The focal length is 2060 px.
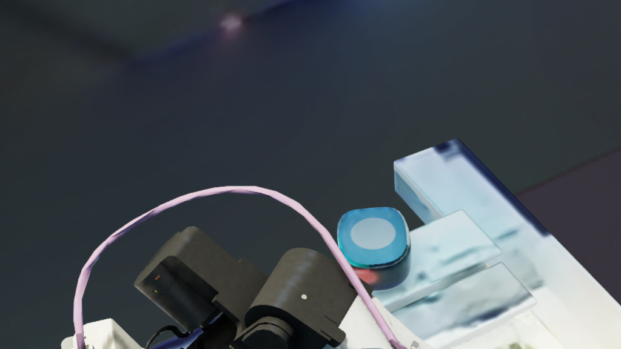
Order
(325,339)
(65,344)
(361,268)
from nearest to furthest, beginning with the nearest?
1. (325,339)
2. (65,344)
3. (361,268)

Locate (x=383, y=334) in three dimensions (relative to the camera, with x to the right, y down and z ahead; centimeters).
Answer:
(5.6, 12.4, 159.0)

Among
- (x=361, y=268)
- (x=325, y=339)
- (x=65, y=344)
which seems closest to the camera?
(x=325, y=339)

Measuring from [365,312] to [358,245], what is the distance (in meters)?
0.38

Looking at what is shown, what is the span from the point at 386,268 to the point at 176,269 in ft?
1.26

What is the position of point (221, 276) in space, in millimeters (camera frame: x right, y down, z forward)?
(-70, 80, 1620)

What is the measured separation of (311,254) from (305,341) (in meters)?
0.07

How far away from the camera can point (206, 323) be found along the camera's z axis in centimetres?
164.4

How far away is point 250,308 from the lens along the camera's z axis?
5.188 ft

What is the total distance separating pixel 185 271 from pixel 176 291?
0.02 metres

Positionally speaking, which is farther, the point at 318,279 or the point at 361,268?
the point at 361,268

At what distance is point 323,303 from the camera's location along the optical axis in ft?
5.19

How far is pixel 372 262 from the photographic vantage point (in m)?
1.96

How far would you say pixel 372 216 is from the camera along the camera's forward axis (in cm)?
199.9

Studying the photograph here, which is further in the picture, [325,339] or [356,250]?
[356,250]

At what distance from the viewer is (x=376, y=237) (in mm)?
1978

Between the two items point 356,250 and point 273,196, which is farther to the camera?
point 356,250

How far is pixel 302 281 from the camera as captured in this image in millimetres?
1586

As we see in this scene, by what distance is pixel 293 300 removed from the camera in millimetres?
1573

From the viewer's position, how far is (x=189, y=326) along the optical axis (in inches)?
64.56

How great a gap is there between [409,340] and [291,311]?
0.10 m

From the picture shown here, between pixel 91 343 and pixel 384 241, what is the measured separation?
0.41 metres

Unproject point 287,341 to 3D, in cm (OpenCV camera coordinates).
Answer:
(-1.7, 12.7, 156.9)
